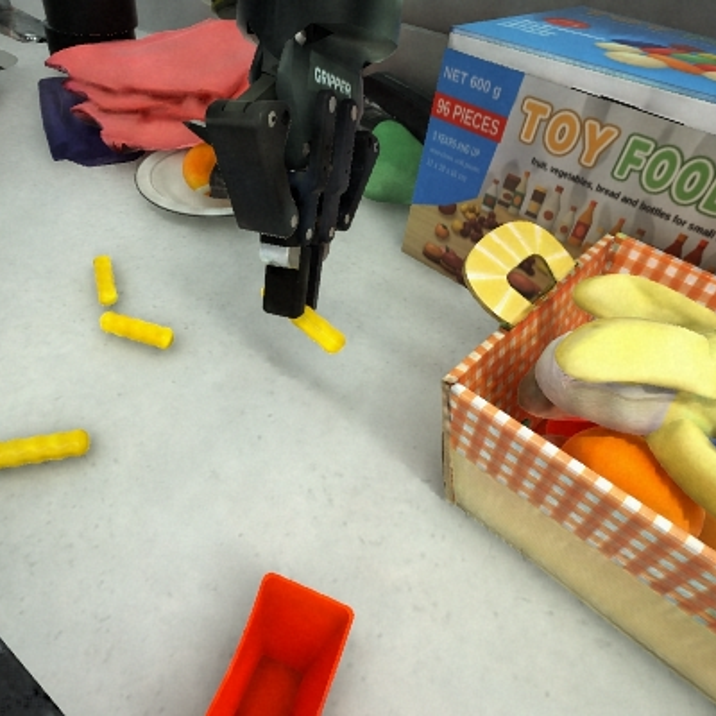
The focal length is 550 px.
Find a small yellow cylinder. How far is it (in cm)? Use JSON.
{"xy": [305, 323], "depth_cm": 28.7}
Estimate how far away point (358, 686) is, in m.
0.240
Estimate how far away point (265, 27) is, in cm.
22.8
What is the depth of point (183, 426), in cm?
33.2
